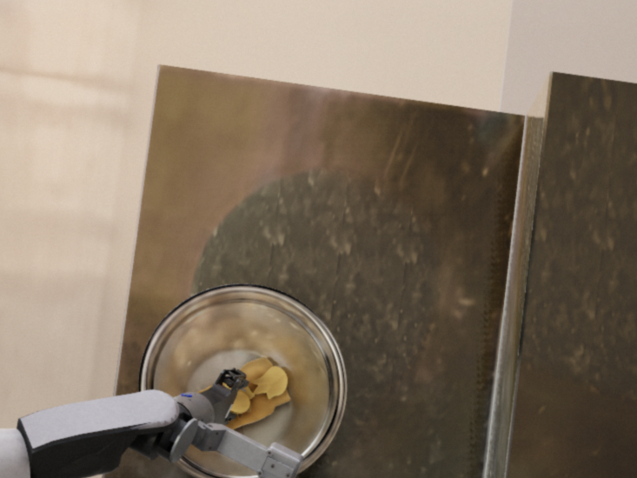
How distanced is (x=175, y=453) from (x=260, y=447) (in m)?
0.128

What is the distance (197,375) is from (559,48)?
4.149ft

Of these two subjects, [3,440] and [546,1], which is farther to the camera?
[546,1]

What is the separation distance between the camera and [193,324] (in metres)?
4.488

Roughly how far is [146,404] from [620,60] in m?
1.618

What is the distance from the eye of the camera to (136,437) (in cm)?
422.2

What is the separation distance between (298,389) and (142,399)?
0.380 m

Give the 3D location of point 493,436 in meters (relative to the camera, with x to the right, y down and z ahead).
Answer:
(0.221, 0.250, 4.519)

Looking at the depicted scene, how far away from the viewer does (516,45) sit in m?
5.581

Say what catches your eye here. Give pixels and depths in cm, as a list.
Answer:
- tulip cookie (277, 381): 452.0 cm

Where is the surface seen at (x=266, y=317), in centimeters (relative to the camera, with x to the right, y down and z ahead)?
(-6.6, 9.9, 450.4)

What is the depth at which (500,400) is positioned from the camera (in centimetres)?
448.6

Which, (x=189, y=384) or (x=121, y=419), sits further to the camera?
(x=189, y=384)

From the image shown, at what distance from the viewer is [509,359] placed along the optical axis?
175.19 inches

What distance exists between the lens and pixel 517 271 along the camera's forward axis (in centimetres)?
449.9

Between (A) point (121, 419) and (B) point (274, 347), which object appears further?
(B) point (274, 347)

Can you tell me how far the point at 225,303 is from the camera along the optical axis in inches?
175.57

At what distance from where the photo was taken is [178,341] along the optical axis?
449.4 cm
